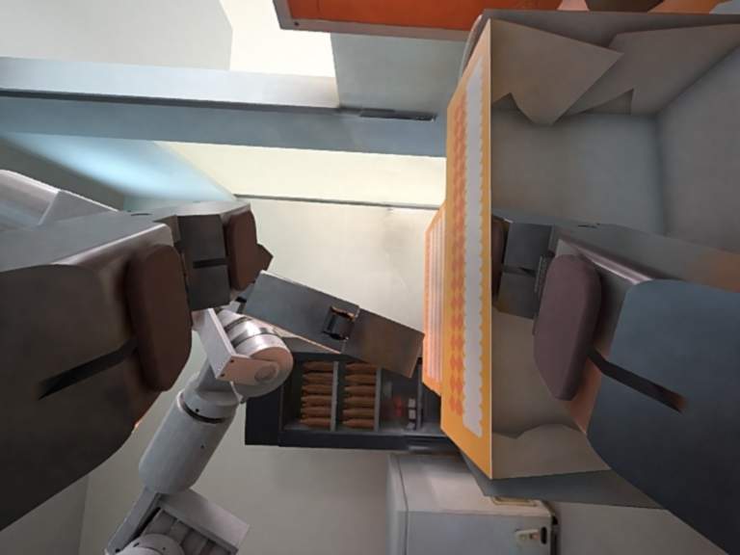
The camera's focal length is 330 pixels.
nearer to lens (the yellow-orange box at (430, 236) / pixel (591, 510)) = The yellow-orange box at (430, 236)
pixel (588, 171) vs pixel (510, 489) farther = Pixel (588, 171)
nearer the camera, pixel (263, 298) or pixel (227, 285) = Pixel (227, 285)
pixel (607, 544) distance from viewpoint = 1361 mm
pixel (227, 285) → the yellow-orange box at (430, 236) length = 269 mm
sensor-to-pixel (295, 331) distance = 225 mm
